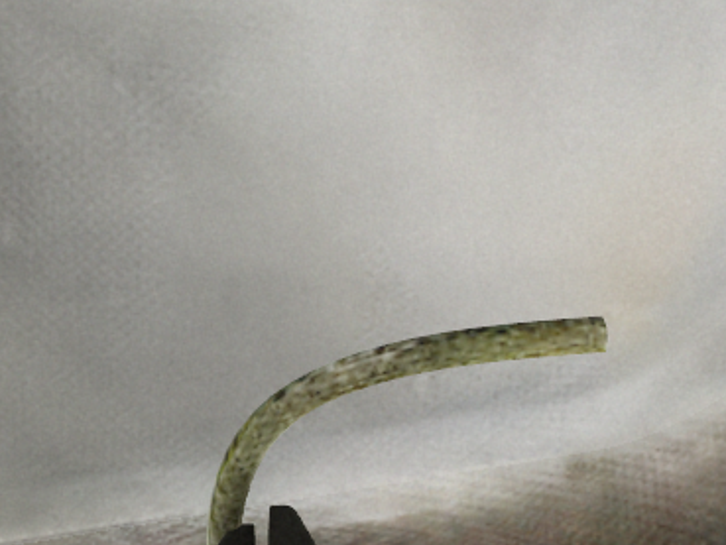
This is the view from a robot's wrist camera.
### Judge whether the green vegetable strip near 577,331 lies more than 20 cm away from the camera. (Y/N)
N.

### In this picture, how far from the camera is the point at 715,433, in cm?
I'd say 22.8 cm.

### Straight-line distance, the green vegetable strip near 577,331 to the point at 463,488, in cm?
13.1 cm

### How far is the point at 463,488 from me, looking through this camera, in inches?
Somewhere near 9.0 in.

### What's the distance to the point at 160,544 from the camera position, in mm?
Depth: 226 mm.

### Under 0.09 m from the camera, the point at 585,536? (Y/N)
N.

